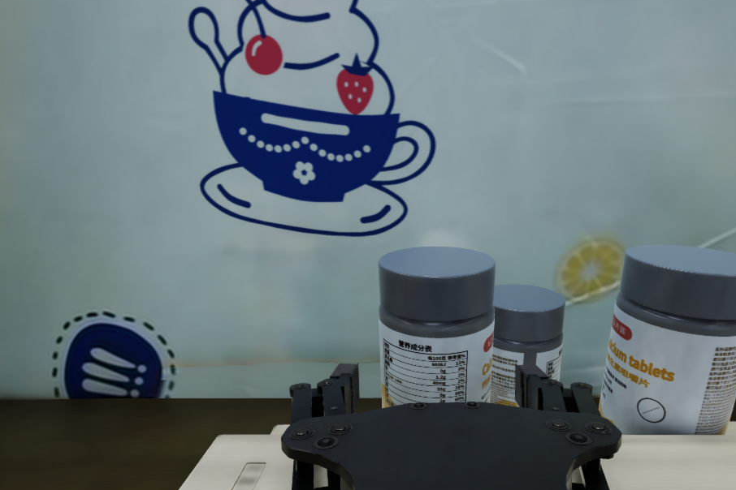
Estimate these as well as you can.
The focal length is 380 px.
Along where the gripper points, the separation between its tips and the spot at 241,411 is 18cm.
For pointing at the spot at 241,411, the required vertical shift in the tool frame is down.
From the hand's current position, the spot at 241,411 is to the left.
